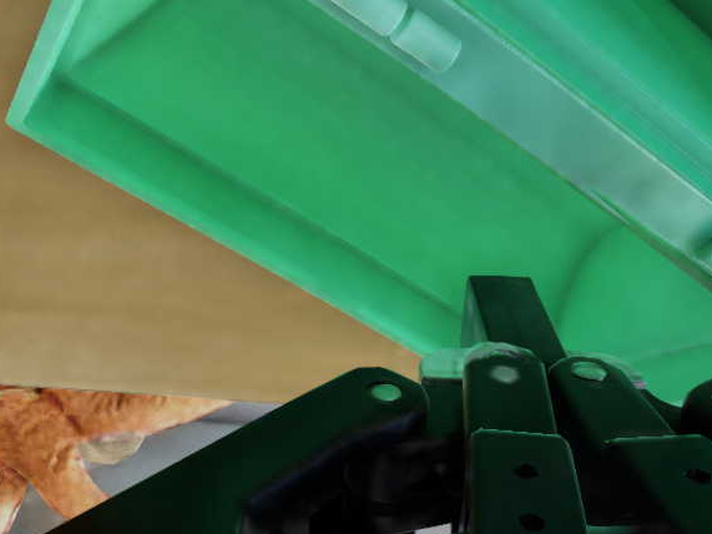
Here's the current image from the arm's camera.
Prompt: Quick one: lateral offset from the jaws to the spot at column 627, row 339?
Response: Right by 33 mm.

Prompt: How far must the end effector move forward until its tips are level with the spot at column 627, row 339?
Response: 17 mm.

Prompt: Which way in the onboard image, up or down, gets the tool pointing at the spot at column 627, row 339?
Response: Down.

